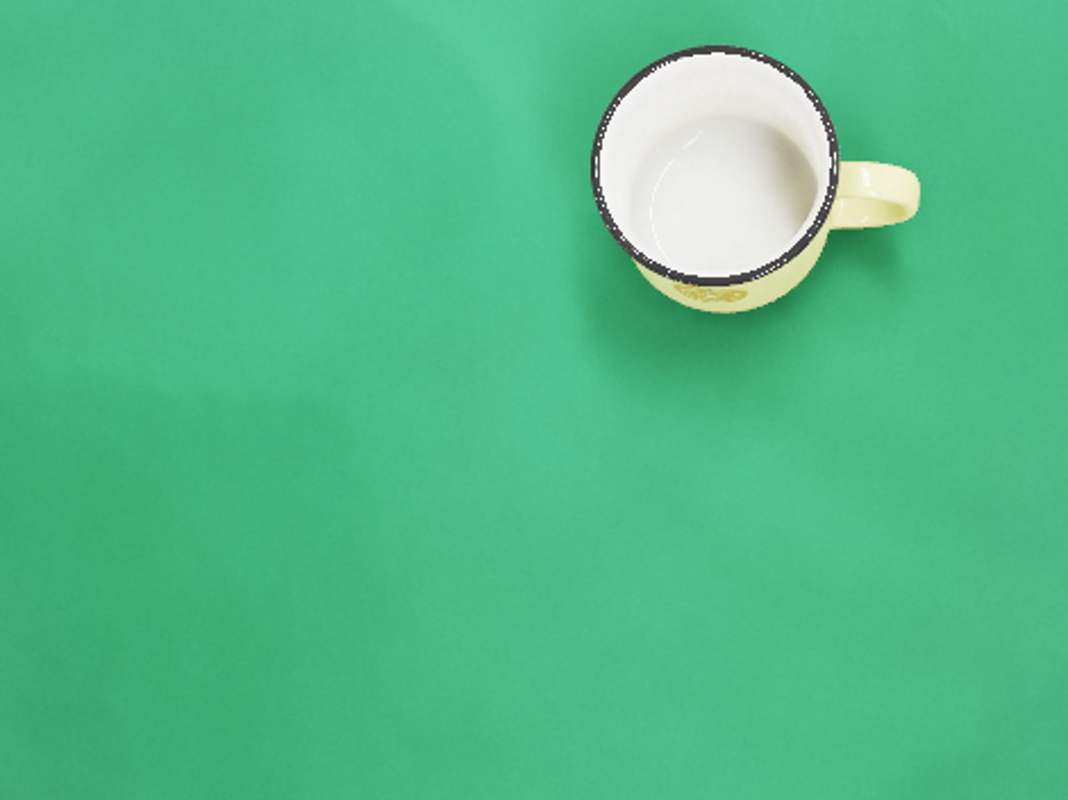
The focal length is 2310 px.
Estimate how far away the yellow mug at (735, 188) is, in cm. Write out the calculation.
Real size ~ 10.5 cm
Edges: (620, 88), (816, 258)
Size in the image = sqrt((816 - 620)**2 + (258 - 88)**2) = 259 px
Depth = focal length * real size / size in the image = 2310 * 10.5 / 259 = 93.6 cm
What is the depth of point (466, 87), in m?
0.98
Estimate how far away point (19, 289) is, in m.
0.96
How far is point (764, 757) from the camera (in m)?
0.91
